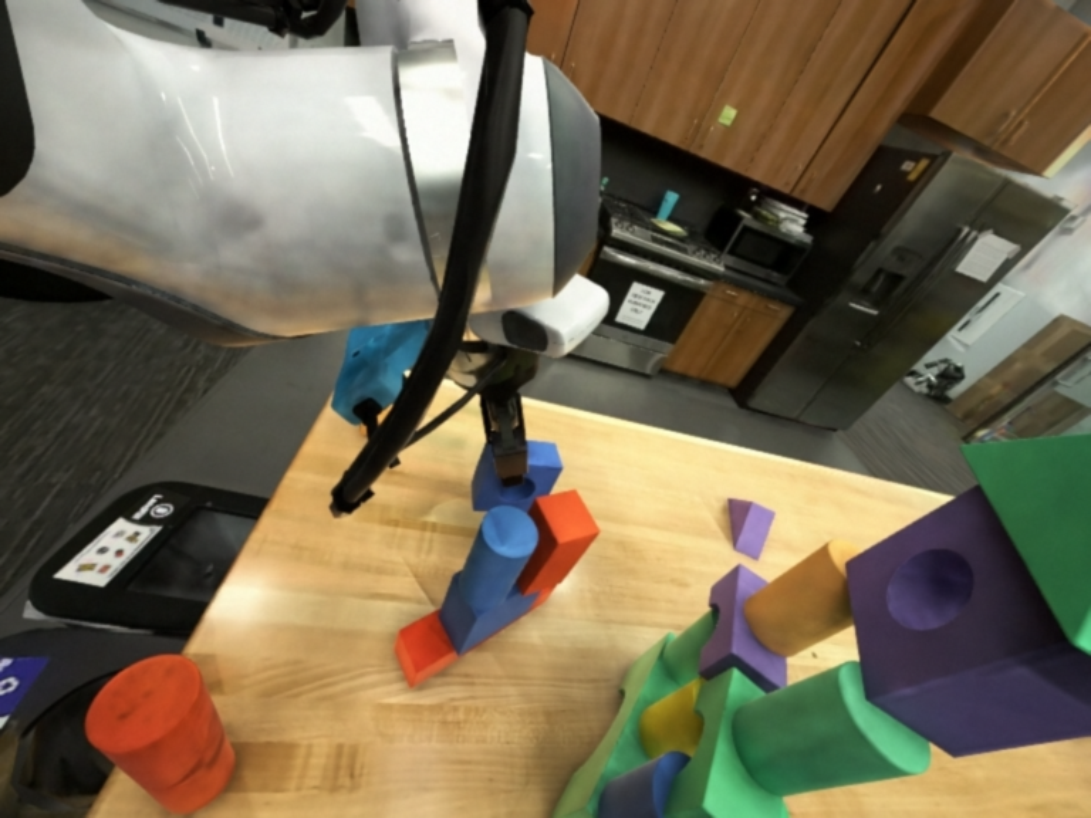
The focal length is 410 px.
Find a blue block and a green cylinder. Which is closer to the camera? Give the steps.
Blue block: at (490, 564), depth ≈ 25.4 cm
Green cylinder: at (843, 747), depth ≈ 16.3 cm
Depths: 16.3 < 25.4
Answer: green cylinder
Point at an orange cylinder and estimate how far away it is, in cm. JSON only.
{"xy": [800, 614], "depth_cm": 23.7}
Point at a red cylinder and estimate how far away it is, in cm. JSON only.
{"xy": [148, 706], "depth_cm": 17.7}
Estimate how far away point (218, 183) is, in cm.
11.8
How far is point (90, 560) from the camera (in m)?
0.703
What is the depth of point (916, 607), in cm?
18.5
